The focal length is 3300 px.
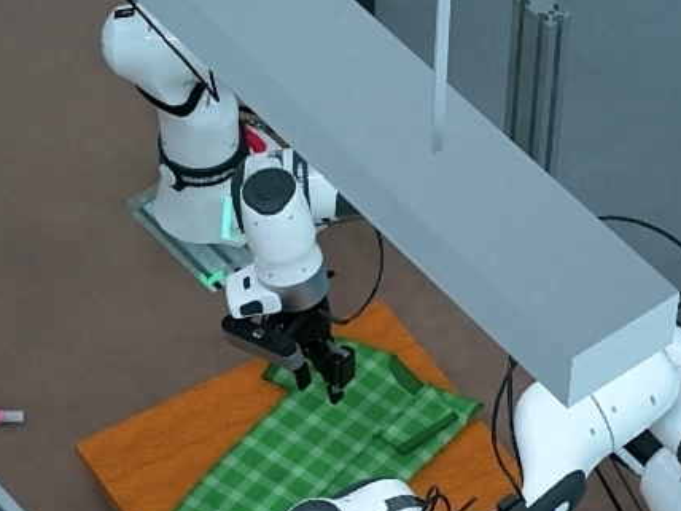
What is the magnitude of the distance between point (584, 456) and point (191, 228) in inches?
49.87

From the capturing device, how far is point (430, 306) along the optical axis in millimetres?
4686

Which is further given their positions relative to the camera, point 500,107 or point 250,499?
point 500,107

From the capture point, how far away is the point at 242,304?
4.178 meters

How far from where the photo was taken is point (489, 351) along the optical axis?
4.633 meters

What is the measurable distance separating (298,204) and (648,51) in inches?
83.06

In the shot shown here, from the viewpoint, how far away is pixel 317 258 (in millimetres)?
4161

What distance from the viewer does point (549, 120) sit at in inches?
186.62

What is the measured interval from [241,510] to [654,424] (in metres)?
0.810

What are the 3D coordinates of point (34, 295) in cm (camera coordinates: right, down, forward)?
(-43.6, 5.7, 469.2)

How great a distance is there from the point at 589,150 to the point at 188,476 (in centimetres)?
176.1

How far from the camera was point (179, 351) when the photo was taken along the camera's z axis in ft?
15.179

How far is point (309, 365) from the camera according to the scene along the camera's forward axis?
4473mm

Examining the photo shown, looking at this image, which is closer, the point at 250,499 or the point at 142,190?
the point at 250,499

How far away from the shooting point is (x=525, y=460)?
3553 mm

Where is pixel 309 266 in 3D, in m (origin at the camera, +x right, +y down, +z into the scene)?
(-0.039, 0.014, 4.150)

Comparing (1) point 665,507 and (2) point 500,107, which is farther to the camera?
(2) point 500,107

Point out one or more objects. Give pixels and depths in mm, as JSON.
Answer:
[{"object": "raised wooden platform", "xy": [139, 484], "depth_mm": 4343}]
